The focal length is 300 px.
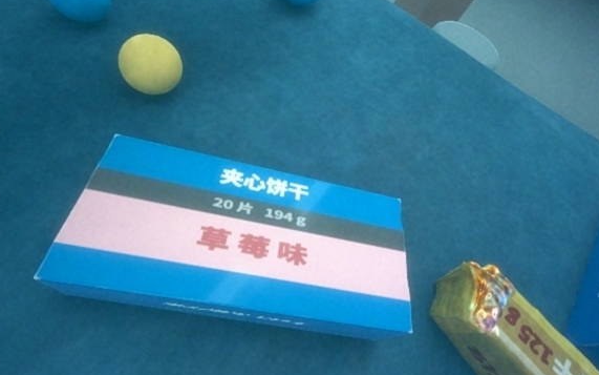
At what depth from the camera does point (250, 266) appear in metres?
0.177

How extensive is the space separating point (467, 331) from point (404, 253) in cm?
6.9

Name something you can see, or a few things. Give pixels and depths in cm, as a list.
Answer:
- yellow cookie pack (492, 334): 19.9 cm
- yellow ball (155, 60): 23.7 cm

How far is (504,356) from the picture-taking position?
199 mm

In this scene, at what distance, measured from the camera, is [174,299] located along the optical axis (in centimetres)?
16.2

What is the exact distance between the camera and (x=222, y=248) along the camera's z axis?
0.584 feet

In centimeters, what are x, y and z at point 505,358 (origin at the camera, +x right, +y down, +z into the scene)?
(13.0, 10.7, 20.0)

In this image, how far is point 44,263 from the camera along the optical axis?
0.499ft

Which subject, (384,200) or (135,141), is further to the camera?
(384,200)

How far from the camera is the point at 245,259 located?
0.178 meters

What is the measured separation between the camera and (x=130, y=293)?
158 millimetres

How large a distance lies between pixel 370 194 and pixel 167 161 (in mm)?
142

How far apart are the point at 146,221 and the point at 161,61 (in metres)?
0.140

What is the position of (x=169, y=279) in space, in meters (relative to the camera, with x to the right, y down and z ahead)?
(-0.068, 0.048, 0.163)

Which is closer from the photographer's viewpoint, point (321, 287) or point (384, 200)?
point (321, 287)

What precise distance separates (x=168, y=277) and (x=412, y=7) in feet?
6.030

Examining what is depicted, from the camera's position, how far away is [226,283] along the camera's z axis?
170 mm

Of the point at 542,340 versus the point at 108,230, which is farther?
the point at 542,340
